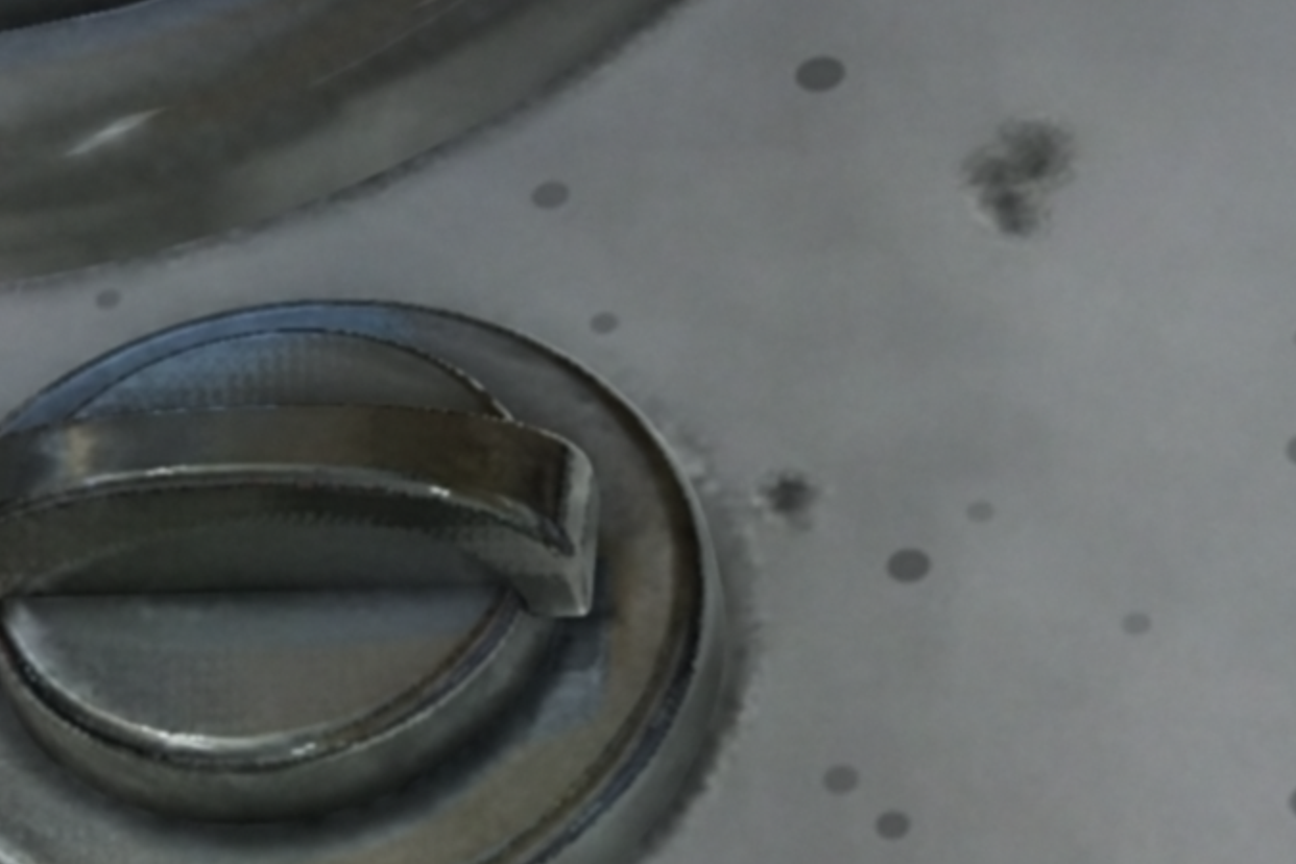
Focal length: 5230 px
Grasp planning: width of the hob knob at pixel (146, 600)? 1.4 inches
